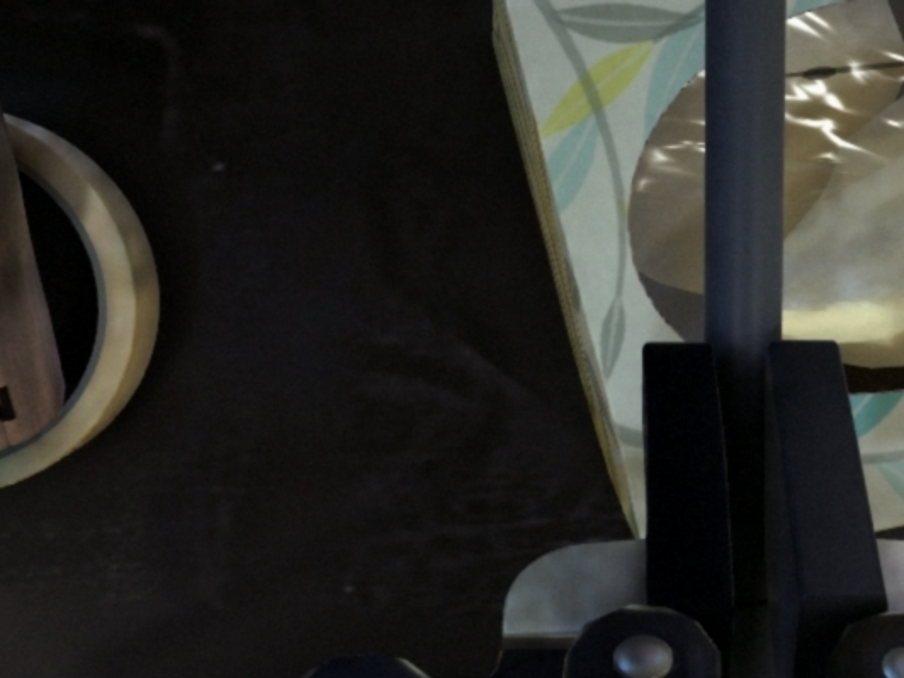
Q: How far sideways must you move the gripper to be aligned with the tape roll located at (118,276)?
(A) 14 cm right
(B) 14 cm left
A: B
Q: I need the approach-axis distance from the fingertips to the tape roll located at (118,276).
(A) 9 cm
(B) 15 cm
(C) 6 cm
A: B
